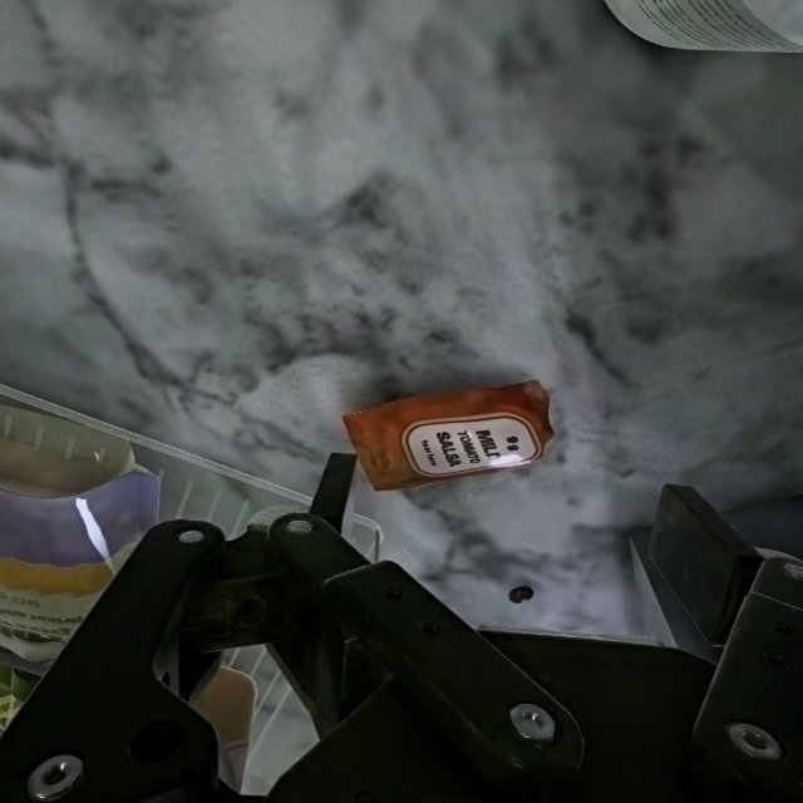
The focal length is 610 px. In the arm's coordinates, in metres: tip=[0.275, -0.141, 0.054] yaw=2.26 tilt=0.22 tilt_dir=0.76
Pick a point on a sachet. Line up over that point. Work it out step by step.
Sachet: at (399, 436)
Spot straight below the gripper: (489, 435)
Offset right in the image ≈ -0.029 m
Offset up in the image ≈ -0.002 m
Image right, in the arm's axes = (cos(yaw), sin(yaw)) = (cos(2.26), sin(2.26)) = (-0.636, 0.772)
Image up, in the arm's axes = (-sin(yaw), cos(yaw)) = (-0.772, -0.636)
Move = offset right · image right + offset up · image up = -0.029 · (-0.636, 0.772) + (-0.002) · (-0.772, -0.636) = (0.020, -0.021) m
New position = tip + move = (0.275, -0.141) + (0.020, -0.021) = (0.295, -0.162) m
Length of the move = √(0.020² + (-0.021)²) = 0.029 m
Lined up before the move (within 0.02 m)? 0.029 ≥ 0.02, so no
